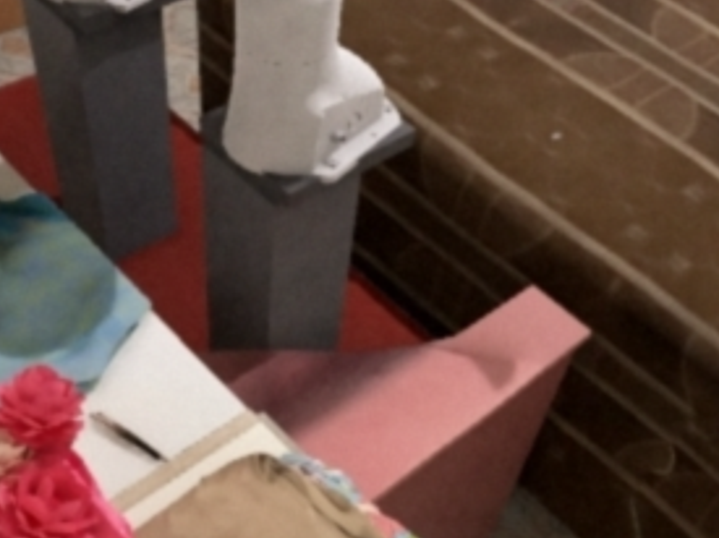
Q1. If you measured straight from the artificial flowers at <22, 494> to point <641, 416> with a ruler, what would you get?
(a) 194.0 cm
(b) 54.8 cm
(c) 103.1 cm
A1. c

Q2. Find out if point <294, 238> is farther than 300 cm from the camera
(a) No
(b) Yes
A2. a

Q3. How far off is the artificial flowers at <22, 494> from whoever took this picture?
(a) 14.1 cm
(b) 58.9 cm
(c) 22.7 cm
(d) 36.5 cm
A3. b

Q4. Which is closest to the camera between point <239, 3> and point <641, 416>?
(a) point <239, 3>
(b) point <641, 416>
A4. a

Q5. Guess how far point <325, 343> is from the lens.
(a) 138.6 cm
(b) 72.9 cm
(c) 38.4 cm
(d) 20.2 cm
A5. a

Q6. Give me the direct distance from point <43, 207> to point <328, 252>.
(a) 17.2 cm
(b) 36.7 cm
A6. b

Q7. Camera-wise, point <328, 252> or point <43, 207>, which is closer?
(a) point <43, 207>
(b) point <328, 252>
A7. a

